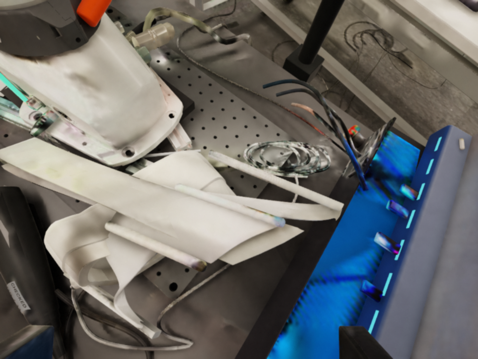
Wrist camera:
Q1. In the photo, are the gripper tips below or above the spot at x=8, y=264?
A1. Below.

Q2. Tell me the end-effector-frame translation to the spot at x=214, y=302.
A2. Left 2.0cm, down 9.5cm, forward 22.7cm.

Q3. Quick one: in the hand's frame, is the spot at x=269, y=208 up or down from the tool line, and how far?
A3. Up 3.3cm.

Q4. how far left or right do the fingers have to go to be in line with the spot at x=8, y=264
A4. Left 24.7cm.

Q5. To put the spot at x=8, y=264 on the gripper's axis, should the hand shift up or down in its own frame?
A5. Down.

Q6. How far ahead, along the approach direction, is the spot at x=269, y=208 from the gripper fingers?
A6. 16.2cm.

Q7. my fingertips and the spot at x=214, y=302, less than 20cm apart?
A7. No.

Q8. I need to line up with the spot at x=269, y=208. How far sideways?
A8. Right 4.6cm.

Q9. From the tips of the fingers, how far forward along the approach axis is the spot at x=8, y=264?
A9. 17.6cm.

